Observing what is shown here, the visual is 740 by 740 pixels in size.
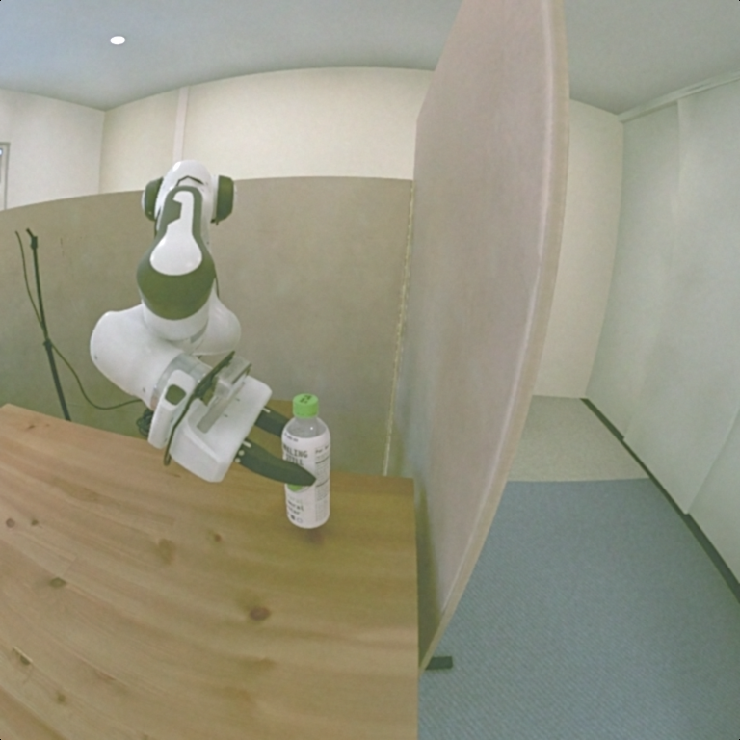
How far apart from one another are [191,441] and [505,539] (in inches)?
57.03

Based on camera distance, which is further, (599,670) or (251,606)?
(599,670)

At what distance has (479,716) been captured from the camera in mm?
662

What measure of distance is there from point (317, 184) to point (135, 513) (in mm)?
1053

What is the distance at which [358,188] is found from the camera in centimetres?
106.2

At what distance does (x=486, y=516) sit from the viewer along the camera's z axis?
1.011 ft

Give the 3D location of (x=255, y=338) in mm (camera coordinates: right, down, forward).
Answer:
(-423, -116, 1287)

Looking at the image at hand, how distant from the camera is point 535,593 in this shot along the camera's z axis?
109.0 centimetres

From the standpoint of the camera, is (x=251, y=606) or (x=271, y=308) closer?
(x=251, y=606)

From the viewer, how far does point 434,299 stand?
66.1cm

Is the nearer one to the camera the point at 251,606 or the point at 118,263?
the point at 251,606

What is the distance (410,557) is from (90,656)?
454 mm

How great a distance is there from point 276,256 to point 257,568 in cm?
100.9

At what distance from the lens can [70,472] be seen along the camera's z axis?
0.517 meters

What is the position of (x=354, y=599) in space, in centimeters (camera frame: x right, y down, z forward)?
(-2.0, 29.0, 39.1)

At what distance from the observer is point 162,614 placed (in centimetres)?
32.2

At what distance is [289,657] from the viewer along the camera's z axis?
30.5 cm
